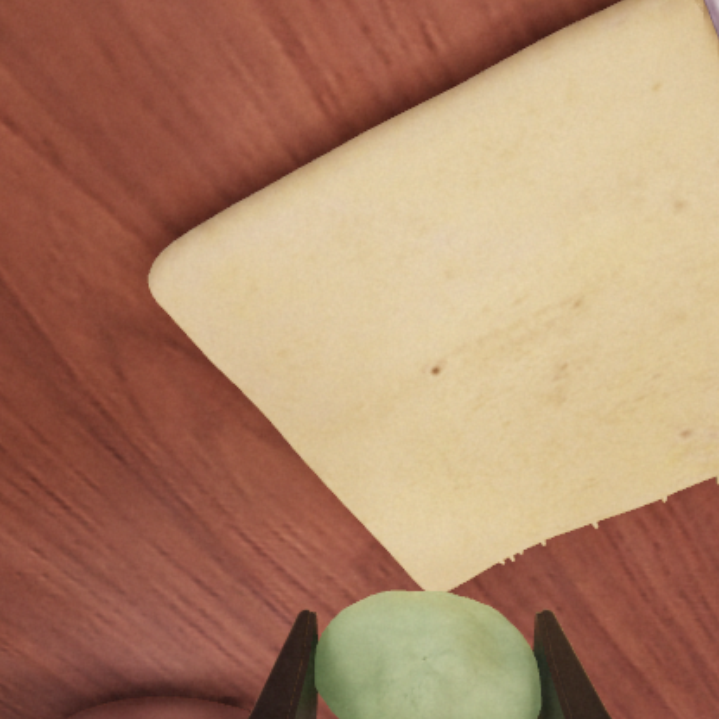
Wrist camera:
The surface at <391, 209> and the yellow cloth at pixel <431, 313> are 2.2 centimeters apart.
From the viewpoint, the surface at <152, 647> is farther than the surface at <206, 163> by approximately 9.1 centimeters.
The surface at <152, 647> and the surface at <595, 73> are 18.8 centimeters apart.
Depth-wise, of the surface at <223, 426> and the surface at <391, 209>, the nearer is the surface at <391, 209>.
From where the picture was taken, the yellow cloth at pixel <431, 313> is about 17.4 centimeters away.
